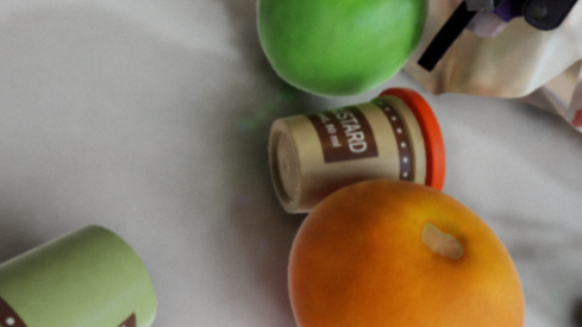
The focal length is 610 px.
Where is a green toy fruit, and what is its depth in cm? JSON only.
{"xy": [373, 18], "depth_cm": 24.5}
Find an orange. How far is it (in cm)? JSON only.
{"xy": [412, 289], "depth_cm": 16.8}
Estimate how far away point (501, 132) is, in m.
0.320
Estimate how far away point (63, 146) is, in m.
0.233
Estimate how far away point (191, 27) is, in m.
0.300
